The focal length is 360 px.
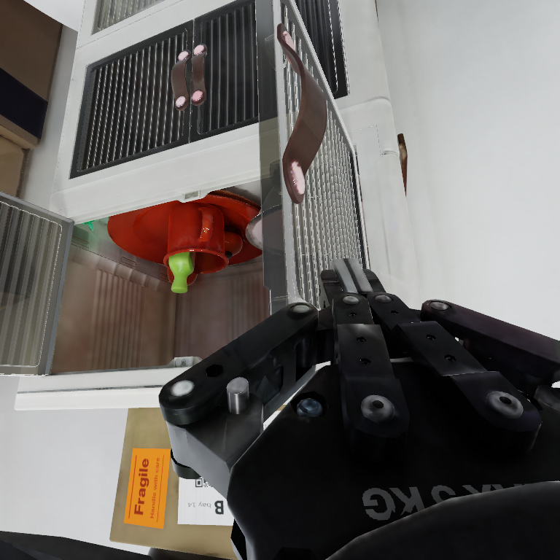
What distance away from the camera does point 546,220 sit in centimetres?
56.9

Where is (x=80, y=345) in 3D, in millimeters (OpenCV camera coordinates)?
(-289, 96, 515)

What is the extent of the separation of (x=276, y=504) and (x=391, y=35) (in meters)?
0.944

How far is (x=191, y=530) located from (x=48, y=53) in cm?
158.7

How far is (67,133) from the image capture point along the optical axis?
1.720 feet

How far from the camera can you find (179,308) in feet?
2.373

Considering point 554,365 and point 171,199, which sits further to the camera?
point 171,199

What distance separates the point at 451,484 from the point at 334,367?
0.037 m

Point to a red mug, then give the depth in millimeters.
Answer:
(186,231), 481 millimeters

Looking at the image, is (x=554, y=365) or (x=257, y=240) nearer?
(x=554, y=365)

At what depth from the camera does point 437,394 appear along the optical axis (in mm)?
85

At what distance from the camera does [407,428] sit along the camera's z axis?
2.59 inches

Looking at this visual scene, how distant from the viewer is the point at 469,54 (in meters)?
0.692

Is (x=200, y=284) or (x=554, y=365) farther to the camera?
(x=200, y=284)

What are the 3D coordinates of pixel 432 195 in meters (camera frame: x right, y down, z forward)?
(0.279, -0.154, 0.650)

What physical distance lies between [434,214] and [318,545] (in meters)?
0.664

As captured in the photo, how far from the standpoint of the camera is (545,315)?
1.763 feet

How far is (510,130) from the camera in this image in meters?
0.626
